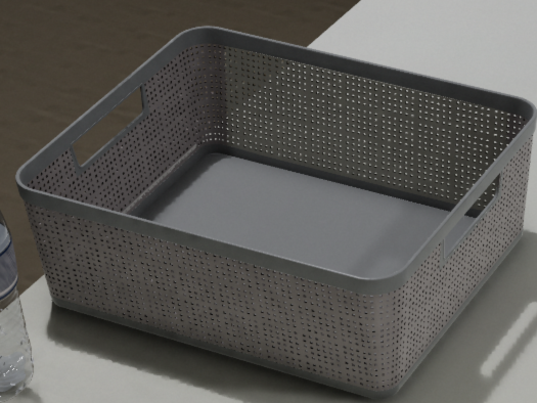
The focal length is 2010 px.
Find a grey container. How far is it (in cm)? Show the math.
Pixel: (303, 226)
Endpoints: (36, 152), (502, 260)
Size in pixels = sqrt((502 - 36)^2 + (260 - 152)^2) = 478 px
Actual size ≈ 39.4 cm
Distance from the camera = focal length * actual size / size in pixels = 2010 * 39.4 / 478 = 165.7 cm
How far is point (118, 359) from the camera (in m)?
1.623
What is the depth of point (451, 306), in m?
1.615
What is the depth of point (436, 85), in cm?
170.7
